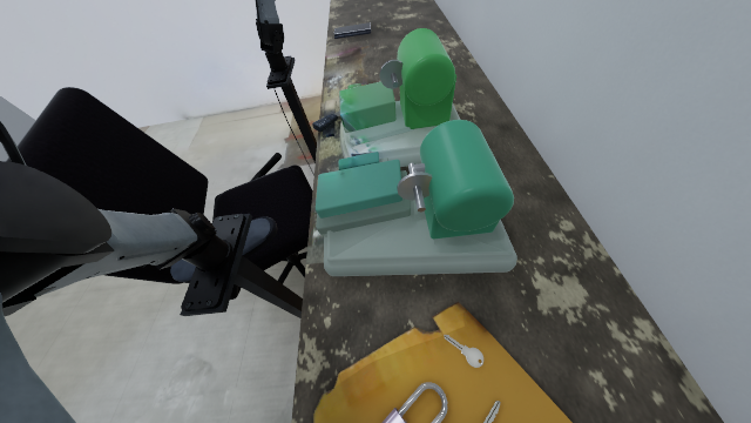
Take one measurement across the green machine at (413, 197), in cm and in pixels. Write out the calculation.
Actual size ≈ 31.7 cm
Endpoints: (315, 200), (513, 195)
Size in the image = √((513 - 315)² + (200 - 195)²) = 198 px
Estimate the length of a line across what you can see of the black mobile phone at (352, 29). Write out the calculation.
Actual size ≈ 16.4 cm
Endpoints: (334, 33), (370, 27)
Size in the image = √((370 - 334)² + (33 - 27)²) = 36 px
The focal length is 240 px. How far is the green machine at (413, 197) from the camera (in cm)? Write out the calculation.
Depth = focal length × actual size / size in the image = 240 × 31.7 / 198 = 38.4 cm
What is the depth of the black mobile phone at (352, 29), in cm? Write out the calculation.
Depth = focal length × actual size / size in the image = 240 × 16.4 / 36 = 109.3 cm
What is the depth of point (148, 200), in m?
0.784
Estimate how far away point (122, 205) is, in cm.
69.5
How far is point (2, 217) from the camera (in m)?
0.112
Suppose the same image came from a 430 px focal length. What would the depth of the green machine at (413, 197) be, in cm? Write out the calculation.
Depth = focal length × actual size / size in the image = 430 × 31.7 / 198 = 68.8 cm
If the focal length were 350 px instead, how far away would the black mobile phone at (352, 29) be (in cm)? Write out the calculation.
Depth = focal length × actual size / size in the image = 350 × 16.4 / 36 = 159.4 cm
